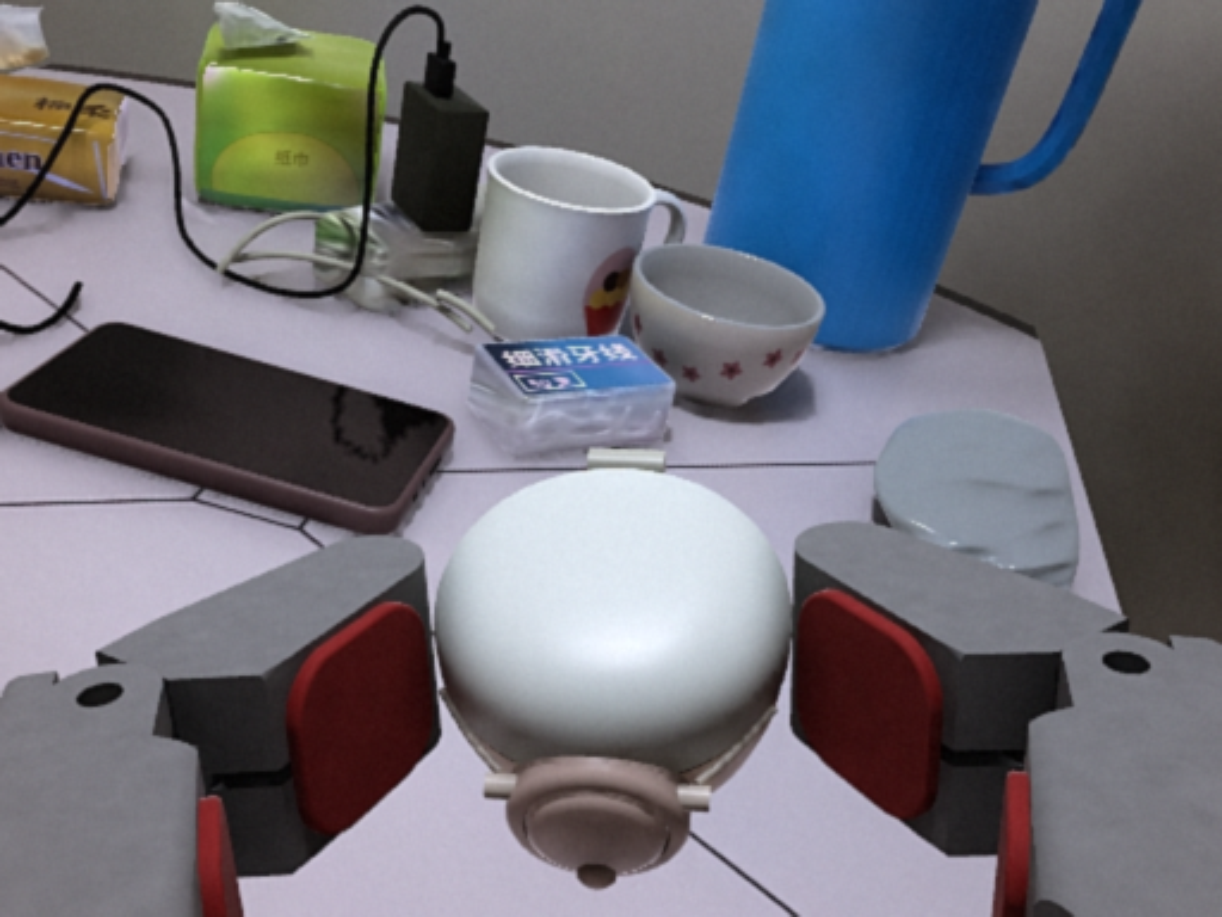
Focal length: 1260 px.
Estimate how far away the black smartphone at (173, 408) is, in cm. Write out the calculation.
Physical size ~ 16.9 cm
Opposite edges: (33, 368), (429, 481)
Apparent size = sqrt((429 - 33)**2 + (481 - 368)**2) = 412 px
Depth = focal length * physical size / apparent size = 1260 * 16.9 / 412 = 51.7 cm
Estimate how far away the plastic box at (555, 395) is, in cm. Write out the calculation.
Physical size ~ 9.5 cm
Opposite edges: (468, 401), (674, 389)
Apparent size = sqrt((674 - 468)**2 + (401 - 389)**2) = 206 px
Depth = focal length * physical size / apparent size = 1260 * 9.5 / 206 = 58.1 cm
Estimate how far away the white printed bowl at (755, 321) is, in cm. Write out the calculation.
Physical size ~ 8.9 cm
Opposite edges: (630, 298), (803, 355)
Apparent size = sqrt((803 - 630)**2 + (355 - 298)**2) = 182 px
Depth = focal length * physical size / apparent size = 1260 * 8.9 / 182 = 61.6 cm
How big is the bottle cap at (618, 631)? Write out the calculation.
Physical size ~ 6.3 cm
Opposite edges: (490, 799), (722, 496)
Apparent size = sqrt((722 - 490)**2 + (799 - 496)**2) = 382 px
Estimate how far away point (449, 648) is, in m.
0.199
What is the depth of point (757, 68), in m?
0.693
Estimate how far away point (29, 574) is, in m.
0.427
